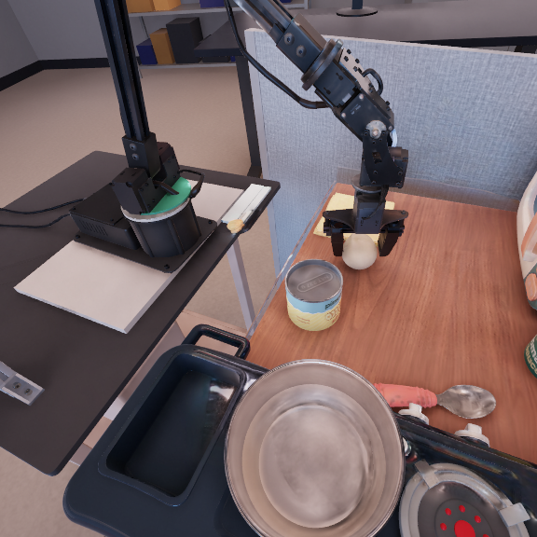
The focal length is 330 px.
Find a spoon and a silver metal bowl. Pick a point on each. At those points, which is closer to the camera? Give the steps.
Spoon: at (485, 404), depth ≈ 31.4 cm
Silver metal bowl: at (289, 436), depth ≈ 26.5 cm
Compare the depths: 26.5 < 31.4
Closer to the camera: silver metal bowl
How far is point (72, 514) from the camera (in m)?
0.244
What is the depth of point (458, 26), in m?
1.299
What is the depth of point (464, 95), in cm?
49.9
